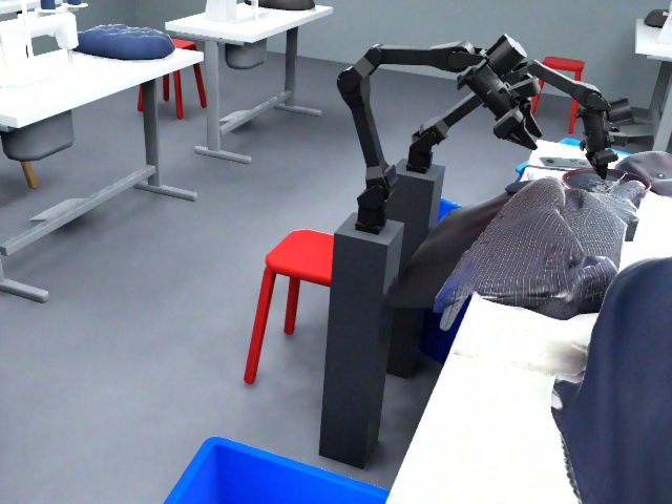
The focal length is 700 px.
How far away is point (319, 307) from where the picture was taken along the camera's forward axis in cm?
277.4

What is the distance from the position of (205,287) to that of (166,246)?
406 millimetres

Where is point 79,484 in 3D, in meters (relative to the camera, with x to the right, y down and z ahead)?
(-0.704, 0.638, 1.906)

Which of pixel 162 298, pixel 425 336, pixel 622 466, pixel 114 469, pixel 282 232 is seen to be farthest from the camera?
pixel 282 232

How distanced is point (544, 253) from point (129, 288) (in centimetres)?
183.6

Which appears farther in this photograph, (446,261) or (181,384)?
(181,384)

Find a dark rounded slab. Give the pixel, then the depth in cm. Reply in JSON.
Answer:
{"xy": [567, 165], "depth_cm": 221.8}

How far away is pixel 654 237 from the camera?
1800 millimetres

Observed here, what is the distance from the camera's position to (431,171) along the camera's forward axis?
2.122 m

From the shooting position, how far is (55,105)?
8.106ft

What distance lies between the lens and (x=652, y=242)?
1777mm

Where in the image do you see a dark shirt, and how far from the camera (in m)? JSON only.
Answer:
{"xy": [485, 253], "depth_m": 1.591}

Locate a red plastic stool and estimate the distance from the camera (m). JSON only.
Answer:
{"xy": [310, 263], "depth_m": 2.137}

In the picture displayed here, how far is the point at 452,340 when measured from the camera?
7.920 ft

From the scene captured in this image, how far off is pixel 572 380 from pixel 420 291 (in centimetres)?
48.3

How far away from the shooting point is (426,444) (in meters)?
1.080

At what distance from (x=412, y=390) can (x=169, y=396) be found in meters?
0.803

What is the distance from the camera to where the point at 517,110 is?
143.1cm

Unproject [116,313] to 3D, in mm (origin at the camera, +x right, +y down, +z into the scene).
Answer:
(-836, 234, 2644)

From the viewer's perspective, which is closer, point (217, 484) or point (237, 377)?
point (217, 484)
